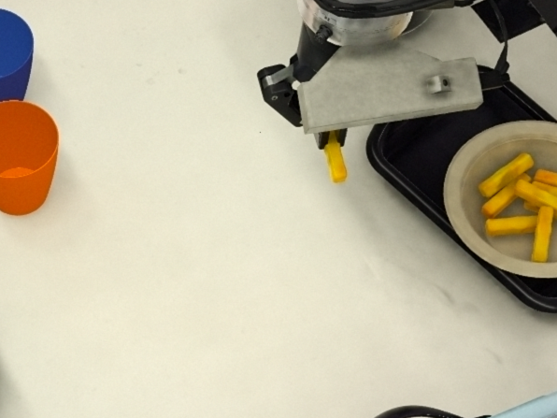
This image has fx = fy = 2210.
I'm wondering how far the orange cup at (23, 137) is from the yellow toy fry at (333, 152). No need to be exact.
=> ~0.3 meters.
How far off is the yellow toy fry at (333, 152) from whoever took this picture? No need to be exact.
=> ~1.8 meters.
Which one is closer up, point (53, 102) or point (416, 91)?
=> Point (416, 91).
is the orange cup at (23, 137) closer than 3 meters to the camera
Answer yes or no.
=> Yes.
distance camera point (451, 182)
No need to be exact.
=> ~1.9 meters.
